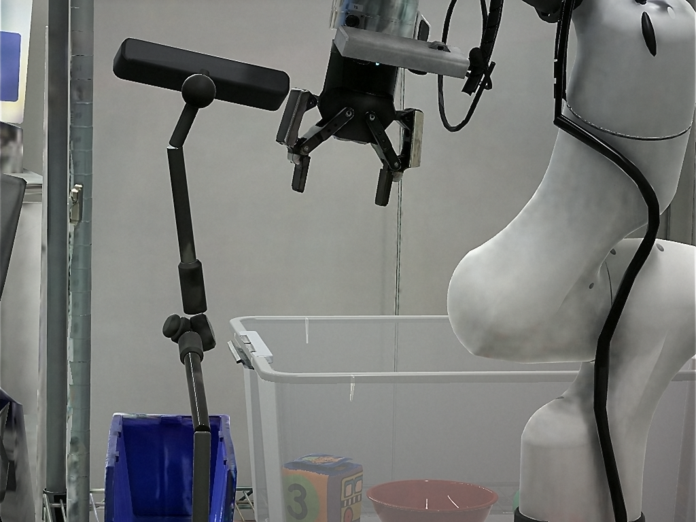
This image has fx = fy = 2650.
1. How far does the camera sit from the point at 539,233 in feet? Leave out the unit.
7.5
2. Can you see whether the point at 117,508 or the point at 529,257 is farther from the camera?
point at 117,508
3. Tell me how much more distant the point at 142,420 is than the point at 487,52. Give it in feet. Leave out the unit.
2.0
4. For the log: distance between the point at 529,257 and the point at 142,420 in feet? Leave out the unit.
3.6
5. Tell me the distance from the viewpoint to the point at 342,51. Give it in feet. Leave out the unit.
8.6
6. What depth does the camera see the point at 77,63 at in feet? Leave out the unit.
9.2
